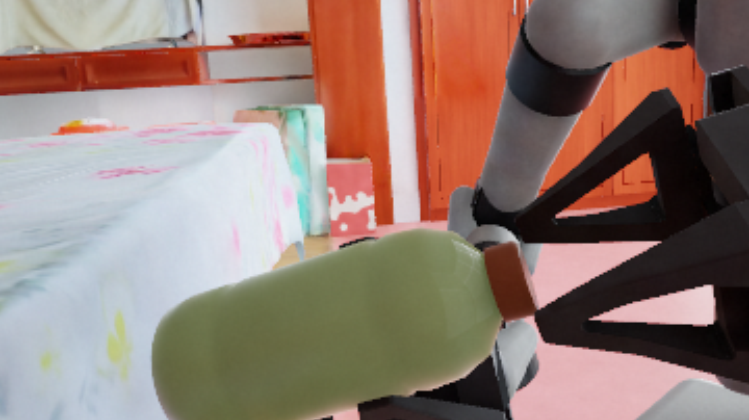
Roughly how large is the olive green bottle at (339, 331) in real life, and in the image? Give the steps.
True size: about 13.5 cm
Edges: (154, 385), (490, 288)
Size in pixels = sqrt((490 - 154)^2 + (385 - 288)^2) = 350 px
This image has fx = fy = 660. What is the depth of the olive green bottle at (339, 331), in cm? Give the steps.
Distance = focal length * true size / size in pixels = 660 * 13.5 / 350 = 25.5 cm
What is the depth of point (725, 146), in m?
0.220
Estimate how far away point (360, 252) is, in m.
0.252
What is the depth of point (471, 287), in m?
0.239
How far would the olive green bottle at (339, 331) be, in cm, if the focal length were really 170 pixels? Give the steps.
Distance = focal length * true size / size in pixels = 170 * 13.5 / 350 = 6.6 cm
